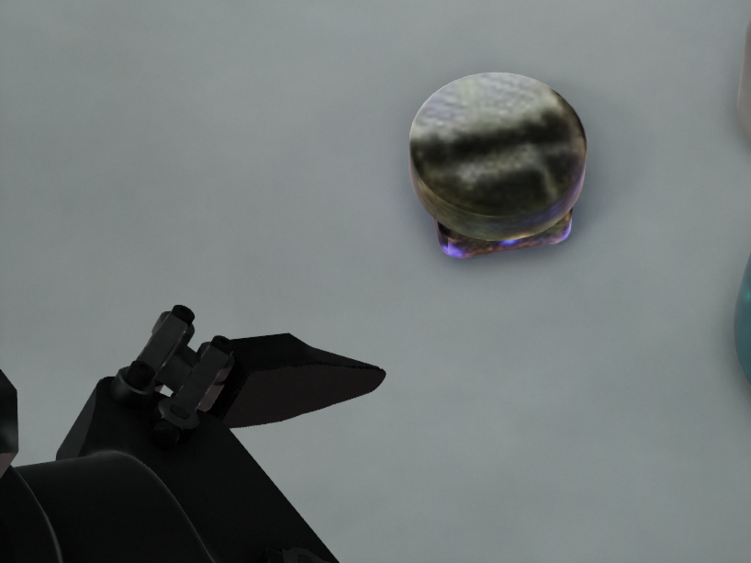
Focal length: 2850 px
The span of the small jar at x=480, y=169 from edge to edge is 6.2 cm.
The camera sees the small jar at x=480, y=169 at a depth of 98.2 cm.
